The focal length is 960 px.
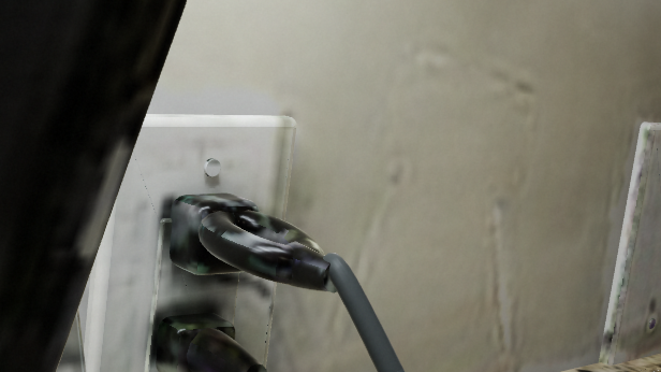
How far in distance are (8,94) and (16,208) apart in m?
0.017

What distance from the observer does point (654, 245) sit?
0.505m

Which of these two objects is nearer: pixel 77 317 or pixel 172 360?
pixel 77 317

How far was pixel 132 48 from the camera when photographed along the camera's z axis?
0.371 feet

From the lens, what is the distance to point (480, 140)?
40.7cm

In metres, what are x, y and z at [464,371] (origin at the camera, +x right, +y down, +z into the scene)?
(0.060, 0.083, 0.431)

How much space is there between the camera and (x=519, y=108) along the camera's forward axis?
1.377 feet

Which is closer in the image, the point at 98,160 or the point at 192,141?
the point at 98,160

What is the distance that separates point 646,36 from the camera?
0.473m

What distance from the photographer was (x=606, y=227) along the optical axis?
484mm

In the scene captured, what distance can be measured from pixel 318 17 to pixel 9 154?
0.767 ft

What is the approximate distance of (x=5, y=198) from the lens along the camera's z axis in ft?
0.379

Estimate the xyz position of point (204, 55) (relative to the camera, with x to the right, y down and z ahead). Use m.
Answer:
(-0.040, -0.042, 0.309)

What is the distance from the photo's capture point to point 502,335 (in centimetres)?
44.5

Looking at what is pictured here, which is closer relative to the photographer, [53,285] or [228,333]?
[53,285]

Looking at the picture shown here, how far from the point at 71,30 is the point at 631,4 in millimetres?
398

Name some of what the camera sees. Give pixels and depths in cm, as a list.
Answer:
- power cord (264,253): 27.0 cm

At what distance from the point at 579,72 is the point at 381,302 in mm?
148
